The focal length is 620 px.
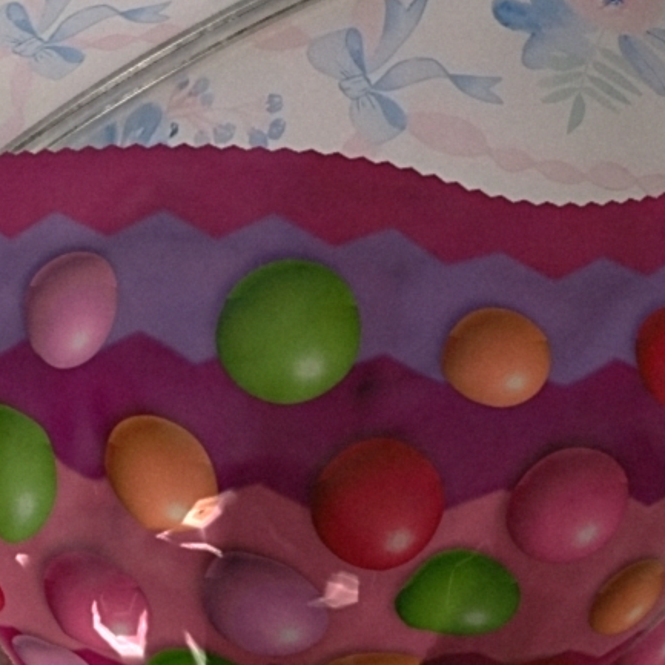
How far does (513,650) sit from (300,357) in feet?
0.159

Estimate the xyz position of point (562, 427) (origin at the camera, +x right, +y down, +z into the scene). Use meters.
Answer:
(0.026, 0.010, 0.065)

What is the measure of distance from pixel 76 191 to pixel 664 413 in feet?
0.246

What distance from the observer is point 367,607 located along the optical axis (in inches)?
2.69

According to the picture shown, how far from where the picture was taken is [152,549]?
71 mm

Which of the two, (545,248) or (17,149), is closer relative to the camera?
(545,248)

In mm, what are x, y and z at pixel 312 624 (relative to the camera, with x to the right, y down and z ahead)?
(-3, 36, 70)

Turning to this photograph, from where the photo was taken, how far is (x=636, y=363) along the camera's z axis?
6.7 cm

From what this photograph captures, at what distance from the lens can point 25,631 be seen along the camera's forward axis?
0.074 meters

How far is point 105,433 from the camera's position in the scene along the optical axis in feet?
0.226

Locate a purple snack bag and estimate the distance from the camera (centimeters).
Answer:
(340, 464), 6.6 centimeters

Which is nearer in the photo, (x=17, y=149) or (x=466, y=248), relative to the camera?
(x=466, y=248)

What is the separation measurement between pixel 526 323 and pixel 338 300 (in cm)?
2.2

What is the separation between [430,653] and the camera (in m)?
0.075

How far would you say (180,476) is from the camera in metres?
0.067

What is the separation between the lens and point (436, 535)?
0.067m

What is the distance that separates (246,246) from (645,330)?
0.159 feet
